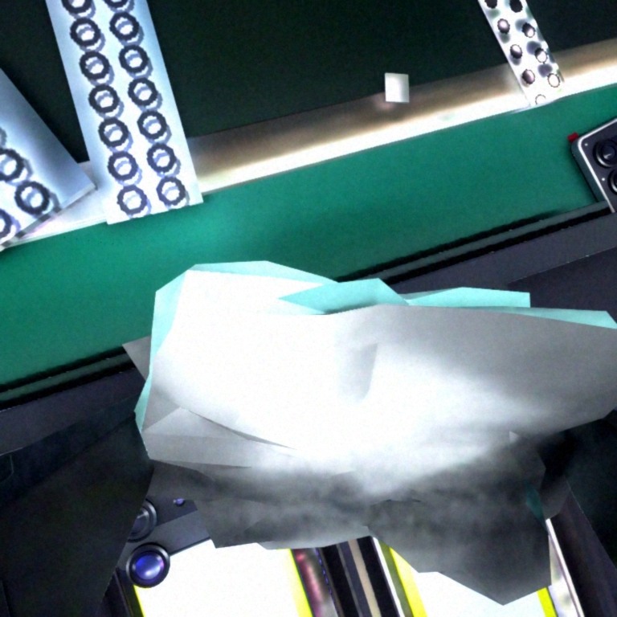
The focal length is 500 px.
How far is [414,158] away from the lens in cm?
28.0

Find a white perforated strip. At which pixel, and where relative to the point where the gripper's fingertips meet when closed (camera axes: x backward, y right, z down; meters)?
(529, 63), offset (-0.176, 0.118, -0.163)

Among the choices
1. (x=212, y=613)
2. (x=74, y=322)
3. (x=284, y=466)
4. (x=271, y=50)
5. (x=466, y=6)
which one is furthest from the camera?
(x=466, y=6)

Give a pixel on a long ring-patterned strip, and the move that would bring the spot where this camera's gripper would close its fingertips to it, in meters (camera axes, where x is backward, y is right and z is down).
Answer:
(128,59), offset (-0.137, -0.097, -0.146)

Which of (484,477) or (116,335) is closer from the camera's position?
(484,477)

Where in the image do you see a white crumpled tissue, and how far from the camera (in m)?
(264,360), 0.087 m

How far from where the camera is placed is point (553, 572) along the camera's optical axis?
22.1cm

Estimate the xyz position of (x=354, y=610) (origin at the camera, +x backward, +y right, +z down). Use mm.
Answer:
(-211, 19, 126)

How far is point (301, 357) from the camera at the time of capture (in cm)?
9.0

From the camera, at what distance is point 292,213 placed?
265mm

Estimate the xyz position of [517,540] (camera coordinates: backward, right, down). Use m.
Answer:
(-0.096, 0.040, 0.044)

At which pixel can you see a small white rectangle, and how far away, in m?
(398, 84), 0.271 m

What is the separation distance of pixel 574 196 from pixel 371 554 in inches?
8.99

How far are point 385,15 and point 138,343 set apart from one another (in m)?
0.254

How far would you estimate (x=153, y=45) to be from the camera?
250mm

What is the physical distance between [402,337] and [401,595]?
0.171 m

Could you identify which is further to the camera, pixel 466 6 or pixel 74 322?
pixel 466 6

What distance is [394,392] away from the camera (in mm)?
86

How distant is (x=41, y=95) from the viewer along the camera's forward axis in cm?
24.2

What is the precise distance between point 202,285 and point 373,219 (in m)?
0.197

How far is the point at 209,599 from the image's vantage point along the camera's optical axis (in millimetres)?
194
